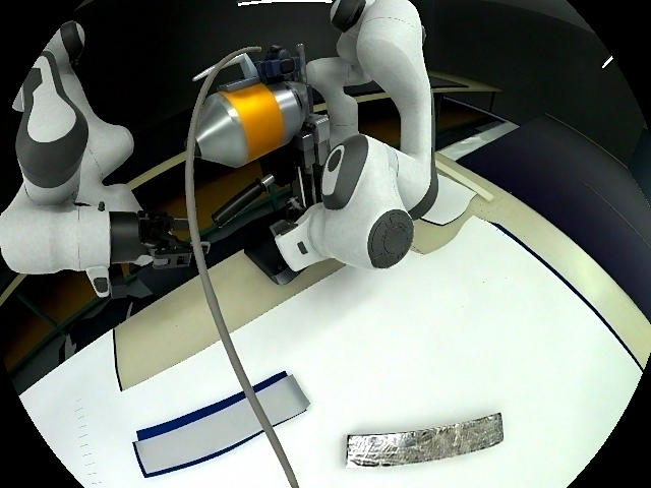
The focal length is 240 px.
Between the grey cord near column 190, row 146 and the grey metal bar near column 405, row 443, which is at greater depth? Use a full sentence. Comparing the grey metal bar near column 405, row 443 and the grey cord near column 190, row 146, the more distant object is the grey metal bar.
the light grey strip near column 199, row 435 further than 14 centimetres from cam Yep
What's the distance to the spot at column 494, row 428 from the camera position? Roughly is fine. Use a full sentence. In this image, the depth of the spot at column 494, row 428 is roughly 23 centimetres.
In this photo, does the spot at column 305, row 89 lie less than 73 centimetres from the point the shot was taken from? Yep
